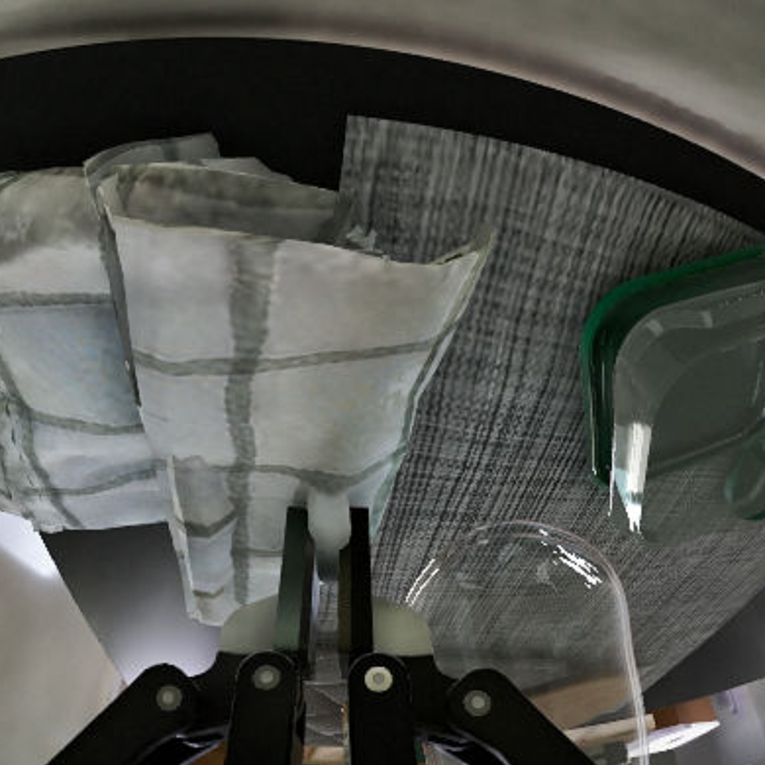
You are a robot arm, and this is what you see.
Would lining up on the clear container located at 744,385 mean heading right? Yes.
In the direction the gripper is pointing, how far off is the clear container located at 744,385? Something like 3.9 cm.
